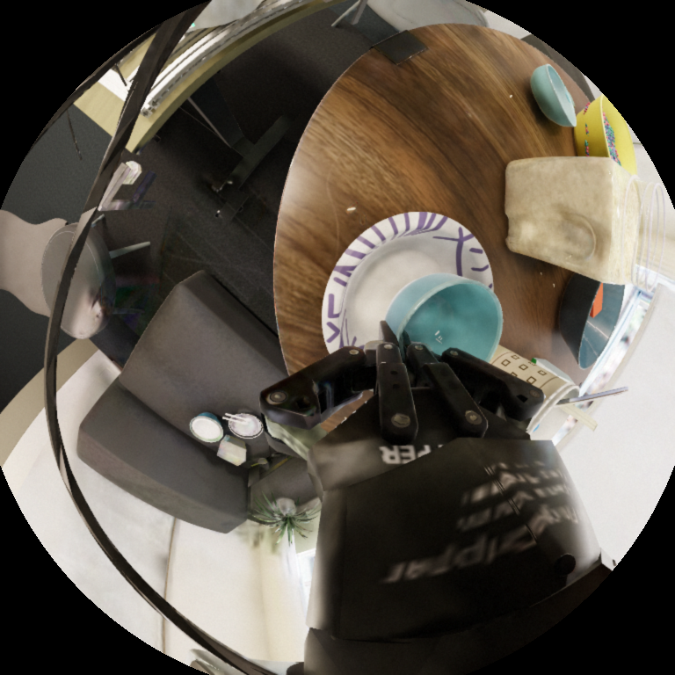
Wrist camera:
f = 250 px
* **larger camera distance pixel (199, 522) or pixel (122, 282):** pixel (122, 282)
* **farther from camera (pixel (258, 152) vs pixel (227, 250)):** pixel (227, 250)
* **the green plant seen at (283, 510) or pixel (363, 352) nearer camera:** pixel (363, 352)
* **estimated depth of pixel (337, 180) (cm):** 15.7
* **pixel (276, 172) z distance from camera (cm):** 98.4
